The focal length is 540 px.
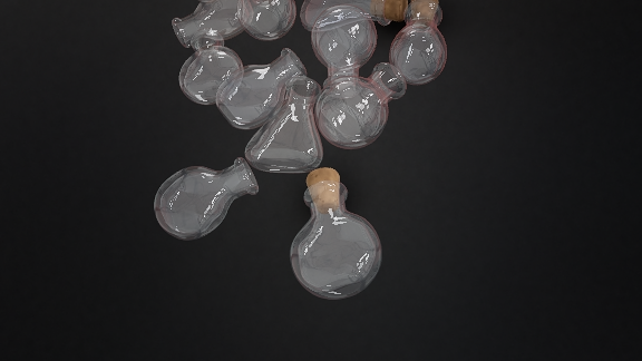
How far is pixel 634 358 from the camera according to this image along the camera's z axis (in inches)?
3.78

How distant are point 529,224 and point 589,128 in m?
0.028

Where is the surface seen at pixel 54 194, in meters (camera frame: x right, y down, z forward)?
(-0.082, 0.004, 0.164)

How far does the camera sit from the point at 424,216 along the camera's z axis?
0.123 metres

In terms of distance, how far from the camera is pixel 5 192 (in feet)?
0.565

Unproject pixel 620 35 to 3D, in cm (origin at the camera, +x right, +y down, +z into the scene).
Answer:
(7.3, -3.6, 13.5)

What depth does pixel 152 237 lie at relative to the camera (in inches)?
5.64

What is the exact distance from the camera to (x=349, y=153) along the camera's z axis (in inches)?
5.49

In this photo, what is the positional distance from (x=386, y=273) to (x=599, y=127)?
58 mm

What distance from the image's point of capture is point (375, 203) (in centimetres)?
12.9

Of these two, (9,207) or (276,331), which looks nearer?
(276,331)

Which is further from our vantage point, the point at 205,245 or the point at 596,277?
the point at 205,245

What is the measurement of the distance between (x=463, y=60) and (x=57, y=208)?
0.124 meters

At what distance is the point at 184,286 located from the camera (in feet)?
0.432

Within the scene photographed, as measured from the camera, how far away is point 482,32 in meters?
0.149
